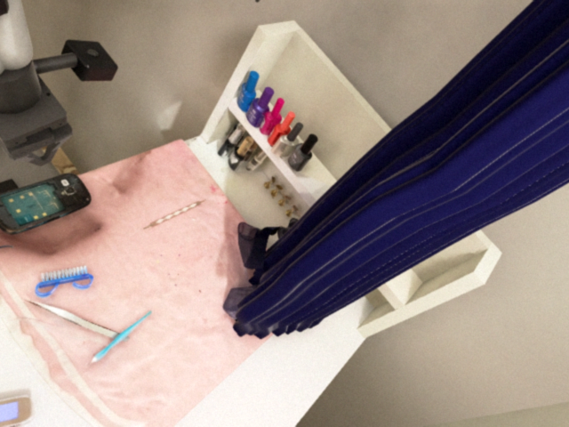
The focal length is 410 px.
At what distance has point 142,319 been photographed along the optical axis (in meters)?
0.550

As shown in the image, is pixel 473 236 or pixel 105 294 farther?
pixel 473 236

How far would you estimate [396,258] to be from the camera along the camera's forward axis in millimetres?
451

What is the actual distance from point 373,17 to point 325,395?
909mm

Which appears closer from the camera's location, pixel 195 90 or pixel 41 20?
pixel 195 90

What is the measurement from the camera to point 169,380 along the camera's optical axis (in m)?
0.533

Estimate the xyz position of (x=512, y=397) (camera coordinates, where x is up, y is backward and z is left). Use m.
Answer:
(-0.325, -0.744, -0.404)

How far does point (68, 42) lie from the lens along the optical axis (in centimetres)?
42.8

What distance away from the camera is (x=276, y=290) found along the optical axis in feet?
1.610

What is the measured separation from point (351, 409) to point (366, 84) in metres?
0.802

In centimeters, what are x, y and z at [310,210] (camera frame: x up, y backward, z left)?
(0.4, -54.6, -3.4)

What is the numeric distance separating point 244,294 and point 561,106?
479 mm

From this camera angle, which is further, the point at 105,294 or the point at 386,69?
the point at 386,69

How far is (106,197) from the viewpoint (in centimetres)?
62.0

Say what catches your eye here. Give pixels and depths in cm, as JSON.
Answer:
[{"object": "purple gel polish bottle", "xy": [255, 121], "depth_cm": 67.4}, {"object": "metal tweezers", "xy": [100, 330], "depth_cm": 51.6}, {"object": "dark grey polish bottle", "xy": [297, 163], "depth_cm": 66.2}, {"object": "dark blue curtain", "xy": [410, 204], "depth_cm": 34.1}]

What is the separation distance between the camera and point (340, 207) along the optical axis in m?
0.468

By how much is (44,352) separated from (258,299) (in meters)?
0.258

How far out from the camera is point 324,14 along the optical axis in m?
0.672
